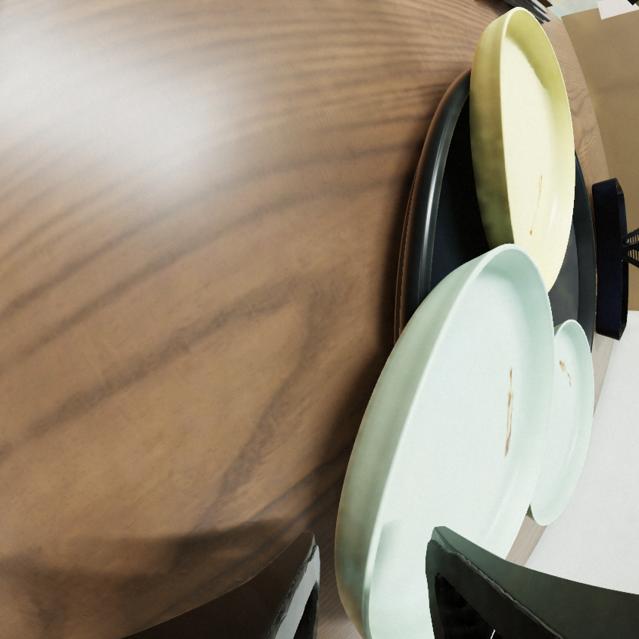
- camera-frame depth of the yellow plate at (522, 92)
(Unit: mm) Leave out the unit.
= 157
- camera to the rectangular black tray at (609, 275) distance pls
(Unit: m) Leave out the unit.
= 0.390
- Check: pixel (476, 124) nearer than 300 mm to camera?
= yes
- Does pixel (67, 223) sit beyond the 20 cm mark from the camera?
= no
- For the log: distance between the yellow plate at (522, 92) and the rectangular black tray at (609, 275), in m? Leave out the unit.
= 0.403
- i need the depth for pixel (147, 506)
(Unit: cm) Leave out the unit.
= 8.4
